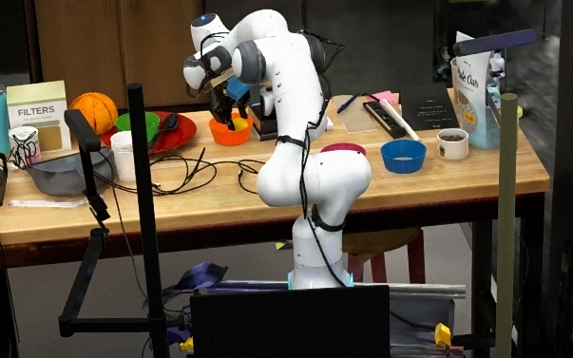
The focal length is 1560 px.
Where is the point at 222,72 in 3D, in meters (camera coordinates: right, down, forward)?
(-0.156, -0.260, 3.806)

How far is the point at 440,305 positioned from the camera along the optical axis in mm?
3593

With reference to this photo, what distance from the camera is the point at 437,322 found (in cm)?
352.8

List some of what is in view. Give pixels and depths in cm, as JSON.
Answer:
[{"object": "black printed card", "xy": [429, 106], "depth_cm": 426.3}, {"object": "box", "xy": [42, 114], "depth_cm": 413.5}, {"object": "flat brown rectangle", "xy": [356, 124], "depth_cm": 424.9}, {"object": "small white container", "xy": [460, 150], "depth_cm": 402.8}]

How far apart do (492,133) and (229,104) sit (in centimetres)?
69.6

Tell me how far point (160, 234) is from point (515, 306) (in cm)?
174.7

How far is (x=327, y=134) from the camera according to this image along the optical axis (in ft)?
13.823

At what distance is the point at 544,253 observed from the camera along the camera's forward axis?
5.536 meters

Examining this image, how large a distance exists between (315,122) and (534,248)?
89.1 cm

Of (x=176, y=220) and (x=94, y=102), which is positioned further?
(x=94, y=102)

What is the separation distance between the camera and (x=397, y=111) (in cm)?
432.2

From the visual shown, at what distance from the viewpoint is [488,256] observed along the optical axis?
465.4 centimetres

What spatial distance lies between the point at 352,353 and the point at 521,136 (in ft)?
4.213

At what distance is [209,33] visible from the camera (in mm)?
3956

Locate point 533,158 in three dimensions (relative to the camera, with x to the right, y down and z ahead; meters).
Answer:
(0.638, -0.054, 4.034)

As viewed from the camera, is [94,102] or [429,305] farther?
[94,102]

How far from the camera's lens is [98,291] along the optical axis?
5.391 meters

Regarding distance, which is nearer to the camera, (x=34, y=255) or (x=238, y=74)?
(x=238, y=74)
